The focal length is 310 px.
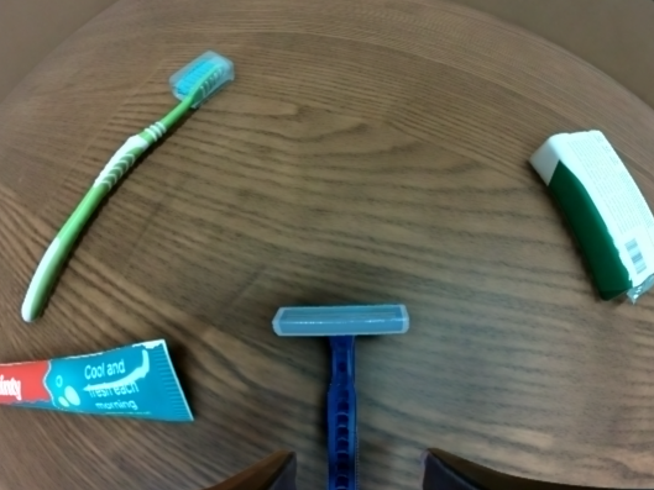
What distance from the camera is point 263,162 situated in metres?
0.14

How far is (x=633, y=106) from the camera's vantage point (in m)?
0.19

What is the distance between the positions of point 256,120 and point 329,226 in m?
0.08

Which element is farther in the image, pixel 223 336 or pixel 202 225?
pixel 202 225

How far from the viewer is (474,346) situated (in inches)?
4.15

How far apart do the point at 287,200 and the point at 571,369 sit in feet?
0.49

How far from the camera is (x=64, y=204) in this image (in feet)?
0.46

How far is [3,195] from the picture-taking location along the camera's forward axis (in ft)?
0.50

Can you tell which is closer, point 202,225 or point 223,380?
point 223,380

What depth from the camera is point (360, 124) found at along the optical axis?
0.15m

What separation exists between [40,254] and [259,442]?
16.3 cm

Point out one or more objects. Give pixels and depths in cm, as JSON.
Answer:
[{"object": "blue razor", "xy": [341, 357], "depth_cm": 10.2}]

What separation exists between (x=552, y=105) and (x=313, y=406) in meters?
0.24

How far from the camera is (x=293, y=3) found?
23.1 cm

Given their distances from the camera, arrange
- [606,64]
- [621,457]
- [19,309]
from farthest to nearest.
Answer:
[606,64] > [19,309] > [621,457]

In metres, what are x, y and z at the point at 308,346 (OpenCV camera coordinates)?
(-0.007, 0.037, 0.108)

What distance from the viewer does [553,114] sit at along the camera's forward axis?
16.5 centimetres

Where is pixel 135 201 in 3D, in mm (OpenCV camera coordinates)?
(-98, -23, 137)
